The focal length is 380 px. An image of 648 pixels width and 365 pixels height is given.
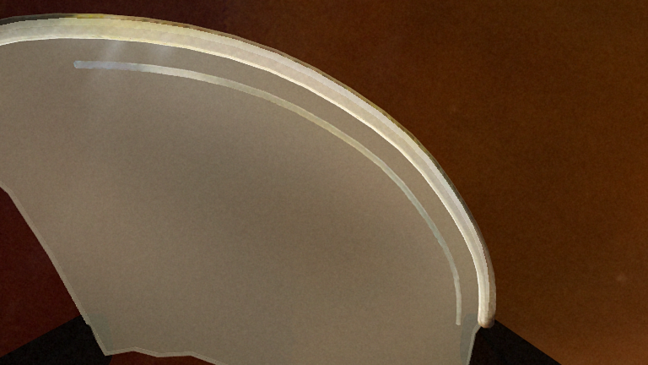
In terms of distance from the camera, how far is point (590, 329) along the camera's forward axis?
4.39 inches

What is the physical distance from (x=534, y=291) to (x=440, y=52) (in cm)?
7.1

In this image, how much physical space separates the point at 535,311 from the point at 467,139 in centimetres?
5.6

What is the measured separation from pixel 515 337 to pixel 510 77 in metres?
0.056

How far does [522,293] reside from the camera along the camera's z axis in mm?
107

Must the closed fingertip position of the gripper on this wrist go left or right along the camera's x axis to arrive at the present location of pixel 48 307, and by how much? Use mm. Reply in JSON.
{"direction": "left", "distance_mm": 68}

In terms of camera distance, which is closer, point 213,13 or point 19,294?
point 213,13

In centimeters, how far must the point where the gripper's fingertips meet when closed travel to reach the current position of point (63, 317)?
7.2

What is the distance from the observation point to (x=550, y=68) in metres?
0.087

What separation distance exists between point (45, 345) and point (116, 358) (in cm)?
6.0

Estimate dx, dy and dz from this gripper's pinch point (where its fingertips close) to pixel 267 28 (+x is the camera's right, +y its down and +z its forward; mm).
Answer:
(-3, -65, 6)

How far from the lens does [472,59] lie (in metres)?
0.087

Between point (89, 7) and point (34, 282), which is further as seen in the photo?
point (34, 282)

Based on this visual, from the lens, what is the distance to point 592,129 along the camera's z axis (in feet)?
0.301

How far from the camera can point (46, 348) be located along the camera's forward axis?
0.063 m

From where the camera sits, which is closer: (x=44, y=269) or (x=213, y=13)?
(x=213, y=13)

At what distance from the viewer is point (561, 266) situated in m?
0.104

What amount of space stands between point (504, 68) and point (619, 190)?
45mm

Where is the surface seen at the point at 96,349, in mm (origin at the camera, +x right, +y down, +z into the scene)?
(-43, 32, 73)

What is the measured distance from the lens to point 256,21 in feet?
0.275

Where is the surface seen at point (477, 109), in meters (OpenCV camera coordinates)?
(0.036, -0.017, 0.090)

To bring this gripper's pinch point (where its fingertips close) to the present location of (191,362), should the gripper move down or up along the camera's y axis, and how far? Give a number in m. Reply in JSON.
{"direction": "down", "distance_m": 0.023}

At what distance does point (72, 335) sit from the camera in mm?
67

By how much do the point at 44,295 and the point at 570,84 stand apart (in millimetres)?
147

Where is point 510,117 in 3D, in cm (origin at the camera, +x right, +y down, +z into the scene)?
(4.4, -1.5, 9.1)
